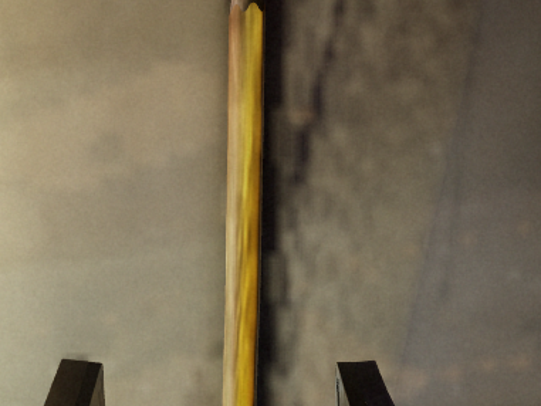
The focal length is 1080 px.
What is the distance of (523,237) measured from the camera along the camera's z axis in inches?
9.56

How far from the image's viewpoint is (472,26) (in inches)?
9.16

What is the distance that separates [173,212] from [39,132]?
0.03m

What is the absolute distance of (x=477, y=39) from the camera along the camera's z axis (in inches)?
9.18

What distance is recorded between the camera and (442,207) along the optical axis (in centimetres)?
24.1

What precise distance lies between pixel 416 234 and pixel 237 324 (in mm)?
44

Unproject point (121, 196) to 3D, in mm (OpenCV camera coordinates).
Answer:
(-33, -1, 238)

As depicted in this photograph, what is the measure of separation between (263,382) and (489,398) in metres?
0.05

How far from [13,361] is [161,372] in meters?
0.03

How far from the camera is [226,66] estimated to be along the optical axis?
0.23m

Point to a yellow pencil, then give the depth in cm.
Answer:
[236, 291], 23.6 cm

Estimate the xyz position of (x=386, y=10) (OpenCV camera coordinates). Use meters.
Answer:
(0.025, -0.041, 0.231)

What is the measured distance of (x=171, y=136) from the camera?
23.5cm

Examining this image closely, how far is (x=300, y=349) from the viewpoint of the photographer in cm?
24.7

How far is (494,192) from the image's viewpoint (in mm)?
240
